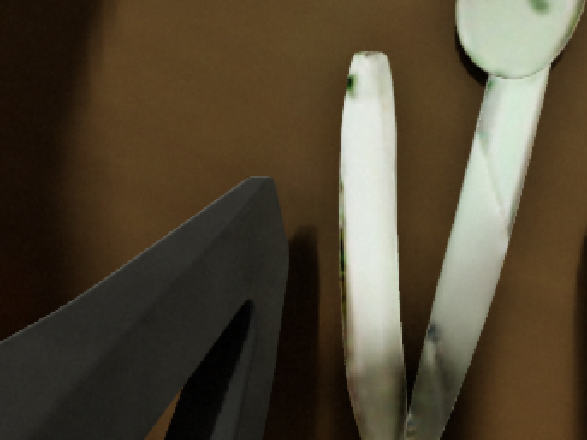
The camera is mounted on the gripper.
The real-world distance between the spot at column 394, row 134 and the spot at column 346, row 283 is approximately 2.6cm.
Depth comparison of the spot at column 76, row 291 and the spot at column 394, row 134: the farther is the spot at column 76, row 291.
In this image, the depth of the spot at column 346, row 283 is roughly 12.5cm.
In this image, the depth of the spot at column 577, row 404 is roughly 12.6cm.
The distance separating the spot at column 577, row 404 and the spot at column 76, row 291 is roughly 8.8cm.
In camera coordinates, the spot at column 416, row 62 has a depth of 11.9cm.
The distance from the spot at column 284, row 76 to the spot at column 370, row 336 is 4.5cm.
